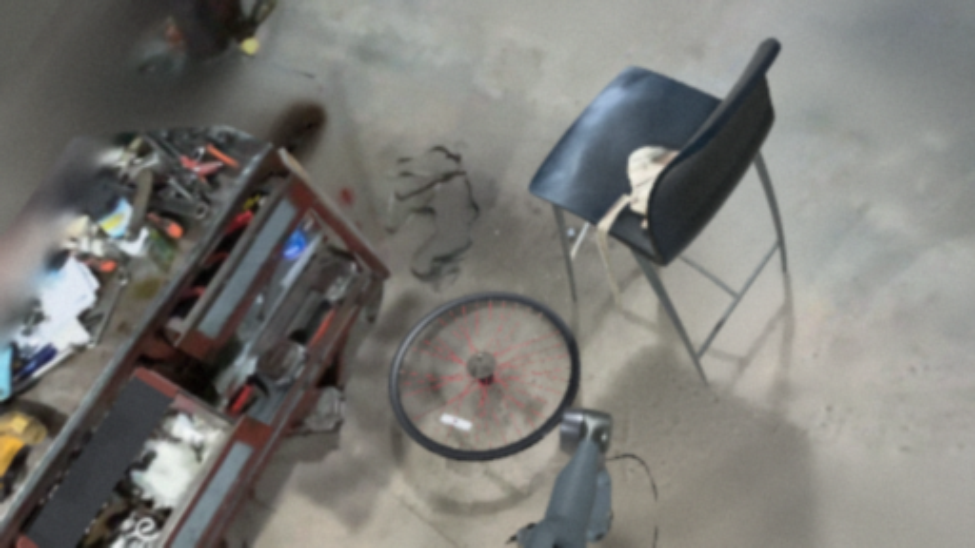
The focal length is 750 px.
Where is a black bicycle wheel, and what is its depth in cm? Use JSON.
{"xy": [555, 417], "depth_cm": 214.7}
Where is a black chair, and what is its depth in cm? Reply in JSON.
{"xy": [665, 122], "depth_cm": 177.6}
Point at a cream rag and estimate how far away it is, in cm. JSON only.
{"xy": [648, 162], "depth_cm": 171.4}
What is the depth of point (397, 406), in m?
2.27
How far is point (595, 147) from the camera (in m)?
1.79
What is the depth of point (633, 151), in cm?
176.9
